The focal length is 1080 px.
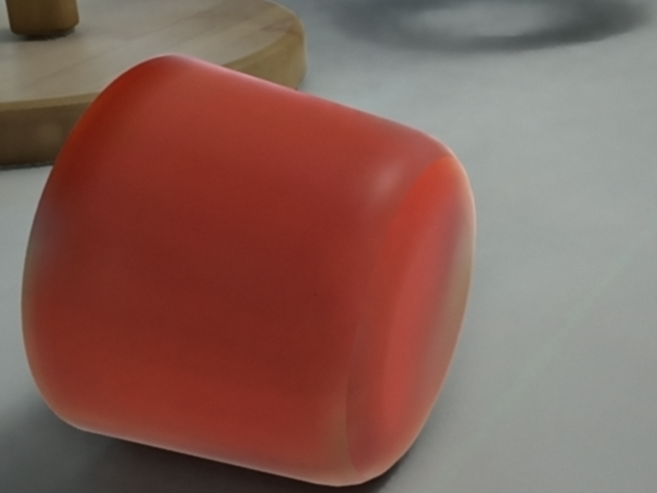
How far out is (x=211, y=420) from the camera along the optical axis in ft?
0.450

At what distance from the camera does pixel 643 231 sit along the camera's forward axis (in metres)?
0.227

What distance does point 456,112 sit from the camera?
1.016ft

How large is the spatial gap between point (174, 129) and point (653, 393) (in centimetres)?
8.7

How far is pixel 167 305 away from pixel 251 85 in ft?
0.114

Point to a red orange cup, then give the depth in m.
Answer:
[224,240], 0.131 m

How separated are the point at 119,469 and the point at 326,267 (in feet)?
0.178

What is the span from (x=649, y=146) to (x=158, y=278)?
0.179m

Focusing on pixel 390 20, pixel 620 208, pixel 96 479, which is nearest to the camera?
pixel 96 479

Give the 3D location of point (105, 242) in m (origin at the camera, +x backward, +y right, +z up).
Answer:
(-0.135, -0.028, 0.001)

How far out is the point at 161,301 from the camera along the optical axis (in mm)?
133

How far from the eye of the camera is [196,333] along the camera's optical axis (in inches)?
5.19

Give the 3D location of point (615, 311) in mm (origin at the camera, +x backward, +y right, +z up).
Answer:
(-196, 53, -12)

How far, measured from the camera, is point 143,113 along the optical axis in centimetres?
14.1

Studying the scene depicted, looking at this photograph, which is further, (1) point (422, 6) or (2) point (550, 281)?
(1) point (422, 6)

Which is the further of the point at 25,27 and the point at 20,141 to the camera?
the point at 25,27

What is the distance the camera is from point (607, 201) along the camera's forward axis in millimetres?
243

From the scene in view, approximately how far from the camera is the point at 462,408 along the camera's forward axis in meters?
0.170
